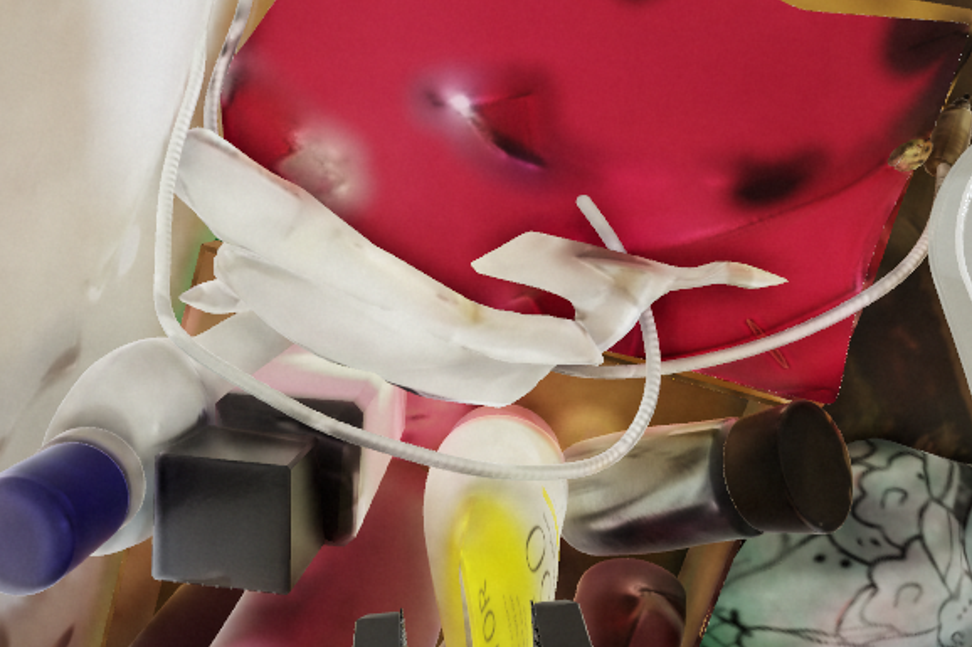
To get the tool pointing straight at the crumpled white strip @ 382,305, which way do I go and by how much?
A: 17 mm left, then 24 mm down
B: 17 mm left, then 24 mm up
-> B
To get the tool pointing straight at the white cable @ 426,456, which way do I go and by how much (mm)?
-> 6 mm left, then 1 mm up
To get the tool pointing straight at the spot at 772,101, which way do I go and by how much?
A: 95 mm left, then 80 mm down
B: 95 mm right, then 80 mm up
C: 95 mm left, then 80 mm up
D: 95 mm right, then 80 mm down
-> B
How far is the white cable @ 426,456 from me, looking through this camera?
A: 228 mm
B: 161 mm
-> A
